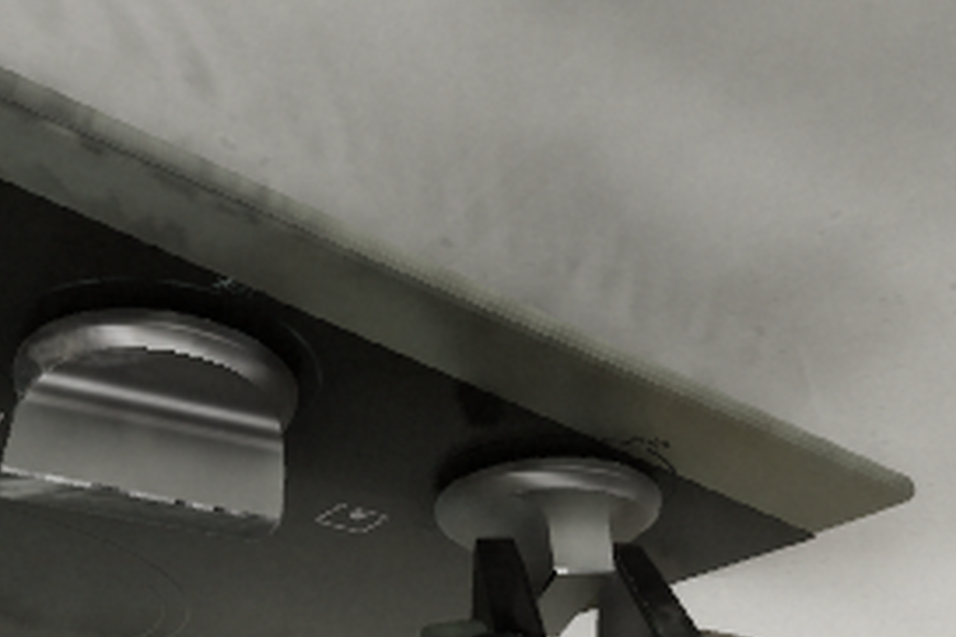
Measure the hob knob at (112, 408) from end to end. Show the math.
Actual span: about 3.7 cm
Edges: (17, 392), (283, 439)
Apparent span = sqrt((283 - 17)^2 + (439 - 392)^2) = 270 px
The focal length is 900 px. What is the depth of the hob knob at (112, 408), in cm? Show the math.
Distance from the camera = focal length * actual span / apparent span = 900 * 3.7 / 270 = 12.3 cm
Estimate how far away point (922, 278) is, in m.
0.123
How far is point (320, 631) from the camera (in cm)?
24.9
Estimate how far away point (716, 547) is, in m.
0.193
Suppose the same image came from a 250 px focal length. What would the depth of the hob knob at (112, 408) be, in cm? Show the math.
Distance from the camera = focal length * actual span / apparent span = 250 * 3.7 / 270 = 3.4 cm
